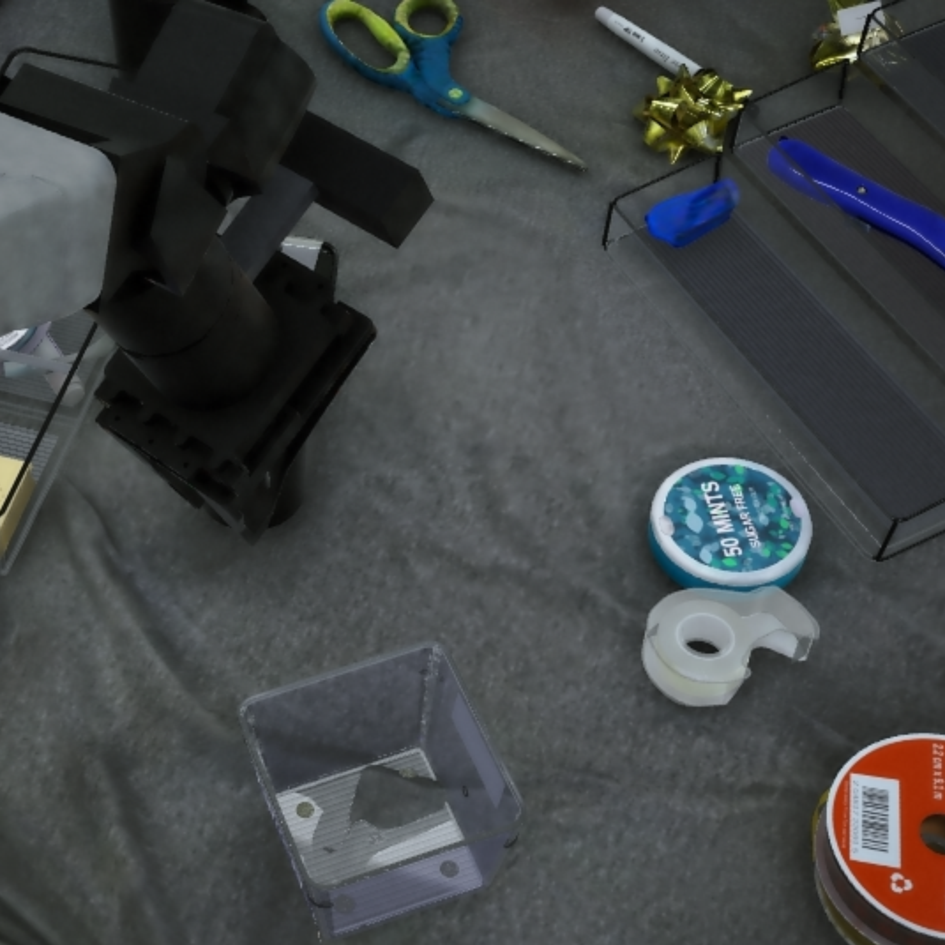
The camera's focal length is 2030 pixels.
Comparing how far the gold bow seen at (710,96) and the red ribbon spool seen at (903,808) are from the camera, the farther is the gold bow.
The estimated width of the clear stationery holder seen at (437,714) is 10 cm.
